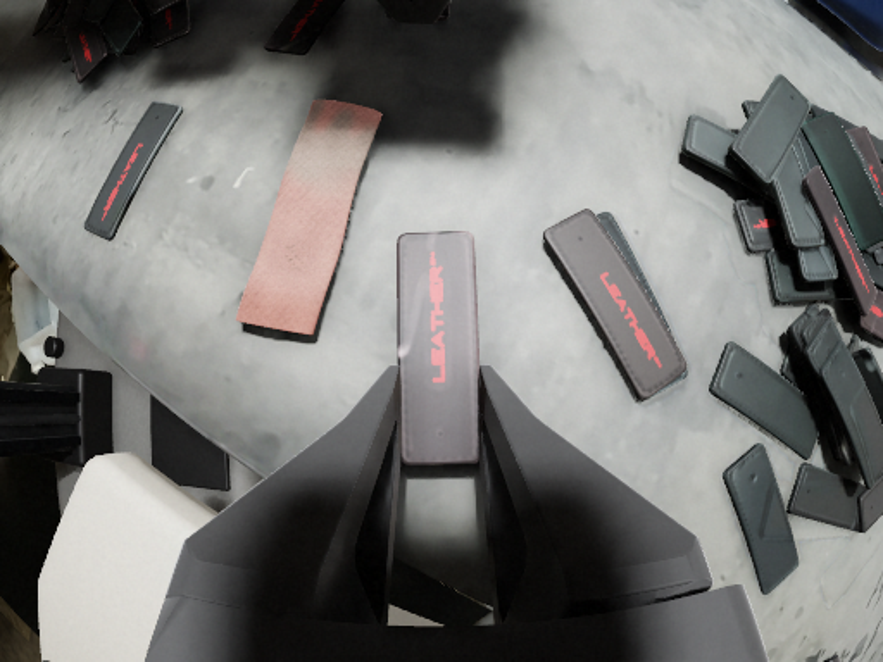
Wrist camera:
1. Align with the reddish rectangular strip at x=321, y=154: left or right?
left
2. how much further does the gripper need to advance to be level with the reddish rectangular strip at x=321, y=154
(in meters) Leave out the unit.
0.064
